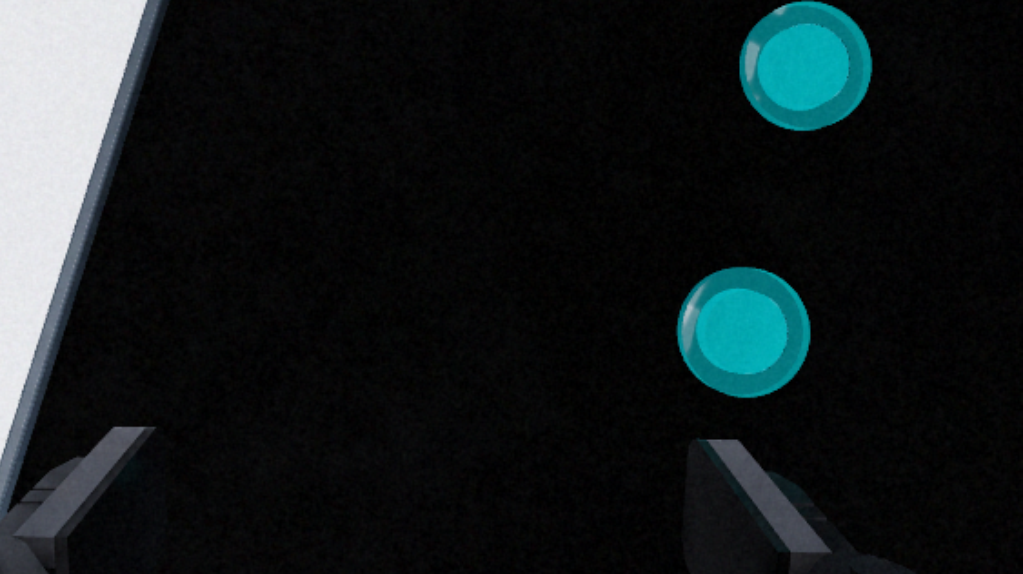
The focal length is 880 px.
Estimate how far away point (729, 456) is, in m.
0.13
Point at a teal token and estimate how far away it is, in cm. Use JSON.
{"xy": [722, 340], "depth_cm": 19.1}
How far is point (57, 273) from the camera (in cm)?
18.8
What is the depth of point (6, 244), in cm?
18.8
